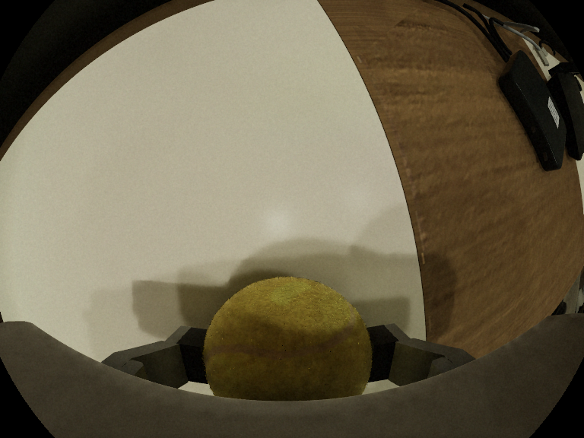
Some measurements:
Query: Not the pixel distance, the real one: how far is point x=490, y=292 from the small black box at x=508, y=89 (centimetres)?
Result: Approx. 18.1 centimetres
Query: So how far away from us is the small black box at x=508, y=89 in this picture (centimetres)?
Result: Approx. 10.8 centimetres
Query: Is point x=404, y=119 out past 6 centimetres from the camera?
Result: Yes
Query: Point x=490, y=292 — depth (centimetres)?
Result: Approx. 11.5 centimetres
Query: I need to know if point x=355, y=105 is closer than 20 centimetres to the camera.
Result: Yes
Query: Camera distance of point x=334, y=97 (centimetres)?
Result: Approx. 11.5 centimetres
